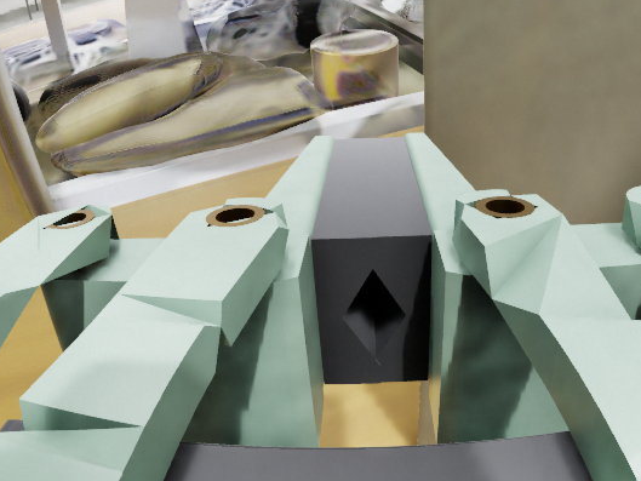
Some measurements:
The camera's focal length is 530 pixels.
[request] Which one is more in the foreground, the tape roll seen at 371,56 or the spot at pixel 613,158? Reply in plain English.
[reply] Comparing how far the tape roll seen at 371,56 and the spot at pixel 613,158 are from the camera, the nearer is the spot at pixel 613,158.
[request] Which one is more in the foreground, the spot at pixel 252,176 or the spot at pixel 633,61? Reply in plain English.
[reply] Comparing how far the spot at pixel 252,176 and the spot at pixel 633,61 are from the camera, the nearer is the spot at pixel 633,61.
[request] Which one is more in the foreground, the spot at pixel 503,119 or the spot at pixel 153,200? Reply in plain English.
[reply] Comparing how far the spot at pixel 503,119 and the spot at pixel 153,200 are from the camera, the nearer is the spot at pixel 503,119.
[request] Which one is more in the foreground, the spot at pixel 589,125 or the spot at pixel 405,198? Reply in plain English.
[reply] Comparing how far the spot at pixel 589,125 and the spot at pixel 405,198 are from the camera, the nearer is the spot at pixel 405,198.
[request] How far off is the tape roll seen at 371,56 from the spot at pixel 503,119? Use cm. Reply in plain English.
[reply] The actual distance between the spot at pixel 503,119 and the tape roll seen at 371,56 is close to 35.7 cm.
